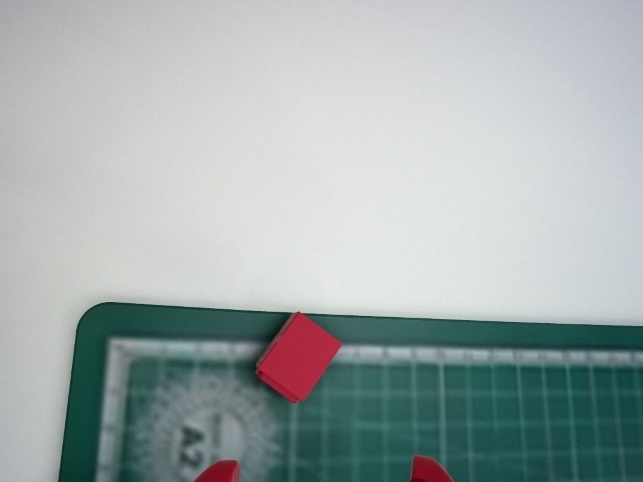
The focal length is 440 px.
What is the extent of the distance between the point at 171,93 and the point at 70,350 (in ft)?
0.290

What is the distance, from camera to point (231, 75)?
157mm

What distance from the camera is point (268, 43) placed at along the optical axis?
162mm

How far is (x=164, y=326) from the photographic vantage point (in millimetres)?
134

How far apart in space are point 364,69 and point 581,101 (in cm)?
9.8

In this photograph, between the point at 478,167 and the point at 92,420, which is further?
the point at 478,167

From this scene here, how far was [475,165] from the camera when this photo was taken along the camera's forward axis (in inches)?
6.74

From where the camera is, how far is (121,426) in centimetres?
12.6

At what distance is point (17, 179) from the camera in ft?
0.445

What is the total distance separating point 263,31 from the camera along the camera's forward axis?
0.533ft

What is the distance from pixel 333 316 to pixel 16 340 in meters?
0.094

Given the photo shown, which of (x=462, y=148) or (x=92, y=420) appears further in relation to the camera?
(x=462, y=148)

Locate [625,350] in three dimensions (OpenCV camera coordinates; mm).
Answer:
(116, 42, 167)

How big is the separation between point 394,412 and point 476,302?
0.050 m

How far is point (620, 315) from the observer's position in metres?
0.173

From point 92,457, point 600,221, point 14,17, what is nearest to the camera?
point 92,457

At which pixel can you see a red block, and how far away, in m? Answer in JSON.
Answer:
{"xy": [301, 368], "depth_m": 0.122}

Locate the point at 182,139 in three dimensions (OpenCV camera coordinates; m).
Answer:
(-0.047, -0.034, 0.149)
